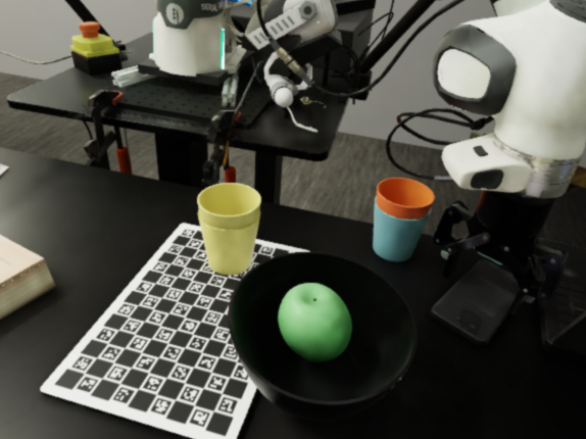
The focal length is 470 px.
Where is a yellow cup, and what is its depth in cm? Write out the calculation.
Location: (231, 205)
Endpoints: (198, 206), (260, 206)
Size in pixels = 260 − 198 = 62 px
Actual size ≈ 7.4 cm
Distance from the camera = focal length × actual size ÷ size in pixels = 470 × 7.4 ÷ 62 = 56.1 cm
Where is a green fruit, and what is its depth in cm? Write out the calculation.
Location: (314, 305)
Endpoints: (286, 294), (343, 351)
Size in pixels = √((343 − 286)² + (351 − 294)²) = 81 px
Actual size ≈ 7.9 cm
Distance from the camera = focal length × actual size ÷ size in pixels = 470 × 7.9 ÷ 81 = 45.8 cm
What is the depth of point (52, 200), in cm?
73.4
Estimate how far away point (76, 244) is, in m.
0.65
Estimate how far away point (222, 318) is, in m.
0.55
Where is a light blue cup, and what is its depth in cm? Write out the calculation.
Location: (389, 240)
Endpoints: (373, 226), (419, 236)
Size in pixels = √((419 − 373)² + (236 − 226)²) = 47 px
Actual size ≈ 6.3 cm
Distance from the camera = focal length × actual size ÷ size in pixels = 470 × 6.3 ÷ 47 = 63.0 cm
